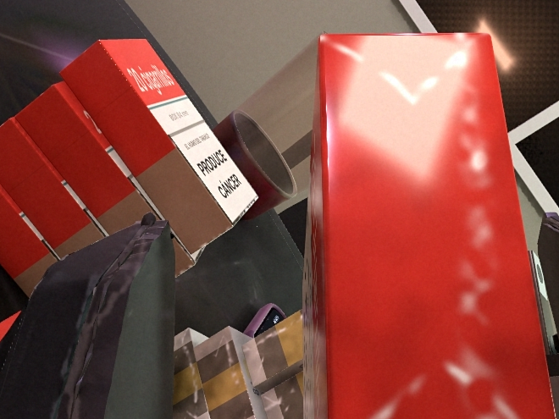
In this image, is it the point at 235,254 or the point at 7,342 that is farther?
the point at 235,254

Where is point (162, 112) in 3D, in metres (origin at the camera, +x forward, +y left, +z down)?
(0.293, 0.048, -0.040)

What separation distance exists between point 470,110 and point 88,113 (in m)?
0.223

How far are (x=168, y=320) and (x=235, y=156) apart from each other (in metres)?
0.462

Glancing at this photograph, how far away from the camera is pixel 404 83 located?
0.299 ft

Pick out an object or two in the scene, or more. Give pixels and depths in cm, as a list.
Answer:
- cigarette pack (425, 328): 7.6 cm

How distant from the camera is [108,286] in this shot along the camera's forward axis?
7.4cm

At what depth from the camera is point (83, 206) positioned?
0.949 feet

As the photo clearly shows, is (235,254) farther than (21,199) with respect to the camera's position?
Yes

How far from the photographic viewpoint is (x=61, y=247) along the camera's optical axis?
0.964ft

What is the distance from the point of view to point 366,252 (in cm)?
8.0

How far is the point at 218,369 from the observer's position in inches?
13.21

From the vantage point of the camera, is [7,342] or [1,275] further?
[1,275]

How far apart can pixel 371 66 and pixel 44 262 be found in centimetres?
23.4

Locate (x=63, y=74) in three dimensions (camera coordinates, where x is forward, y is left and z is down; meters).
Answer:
(0.284, 0.087, -0.055)

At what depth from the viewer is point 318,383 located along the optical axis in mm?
91

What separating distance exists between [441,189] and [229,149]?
1.565 feet

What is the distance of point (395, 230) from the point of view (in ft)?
0.268
